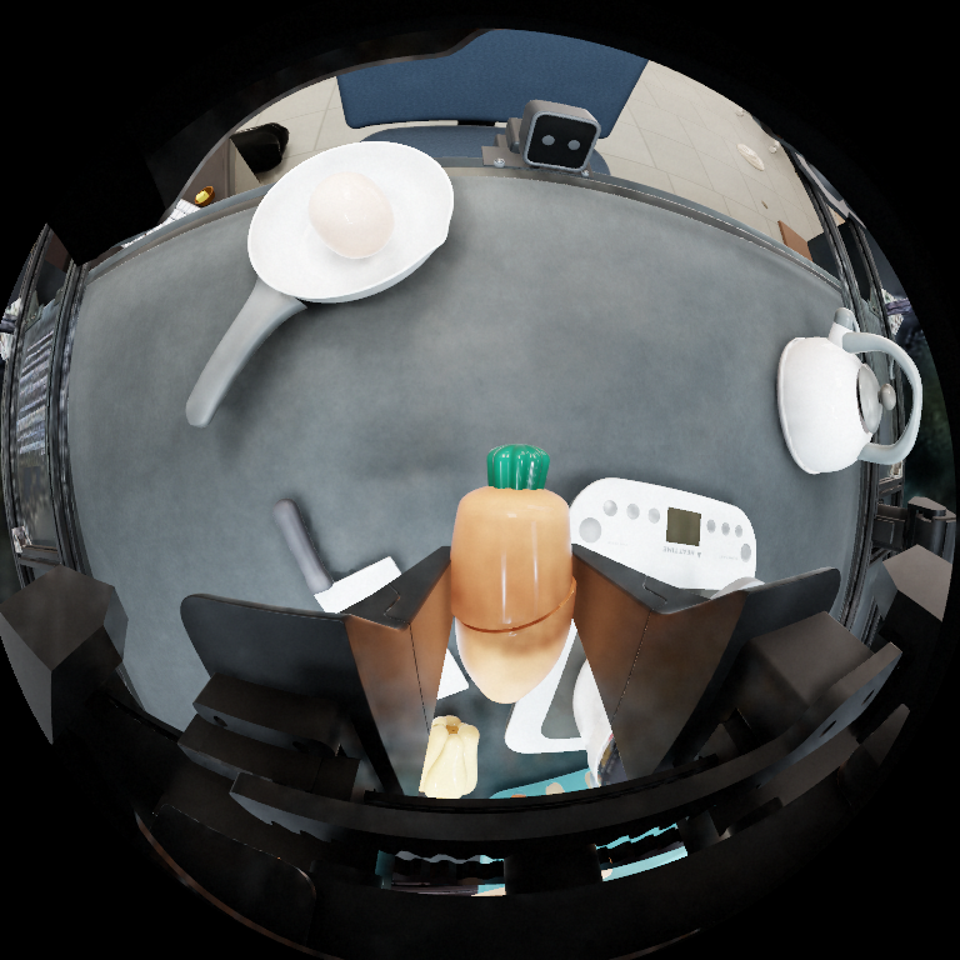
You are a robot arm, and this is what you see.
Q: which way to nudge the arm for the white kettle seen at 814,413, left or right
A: right
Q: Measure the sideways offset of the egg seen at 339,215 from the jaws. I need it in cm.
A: left 7.6 centimeters
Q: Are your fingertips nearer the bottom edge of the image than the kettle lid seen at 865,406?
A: yes
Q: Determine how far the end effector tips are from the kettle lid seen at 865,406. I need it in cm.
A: around 29.5 centimeters
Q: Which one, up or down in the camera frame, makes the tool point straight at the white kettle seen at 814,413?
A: up
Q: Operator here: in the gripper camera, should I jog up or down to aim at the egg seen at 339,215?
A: up
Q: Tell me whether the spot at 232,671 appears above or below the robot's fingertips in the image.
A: below
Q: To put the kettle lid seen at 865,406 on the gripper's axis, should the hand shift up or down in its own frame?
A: up
